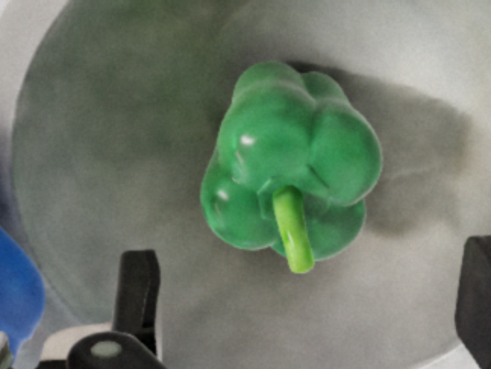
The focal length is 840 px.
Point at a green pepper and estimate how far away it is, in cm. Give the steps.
Pixel: (285, 160)
Edge pixels: (216, 143), (368, 192)
Apparent size = √((368 − 216)² + (192 − 143)²) = 160 px
Actual size ≈ 4.2 cm
Distance = focal length × actual size ÷ apparent size = 840 × 4.2 ÷ 160 = 22.1 cm
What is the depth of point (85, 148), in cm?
25.1
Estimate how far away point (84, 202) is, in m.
0.26
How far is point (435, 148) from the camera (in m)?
0.25
